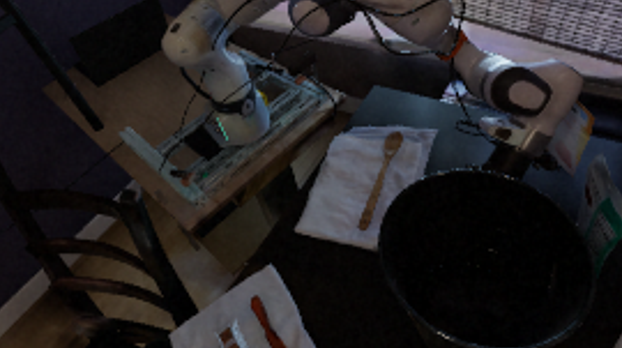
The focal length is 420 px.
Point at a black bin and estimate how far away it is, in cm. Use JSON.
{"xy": [431, 250], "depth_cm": 76.6}
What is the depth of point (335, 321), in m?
0.81
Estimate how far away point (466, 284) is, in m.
0.81
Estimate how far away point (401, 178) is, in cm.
100.1
